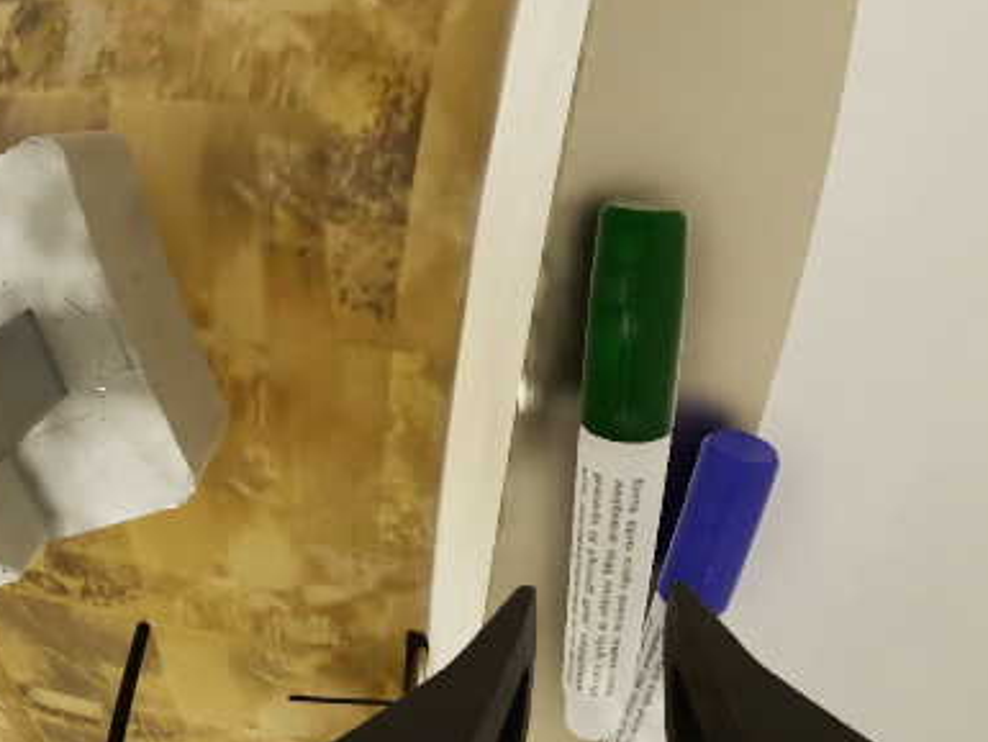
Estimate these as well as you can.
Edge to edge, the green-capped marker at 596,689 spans 0.7 in.
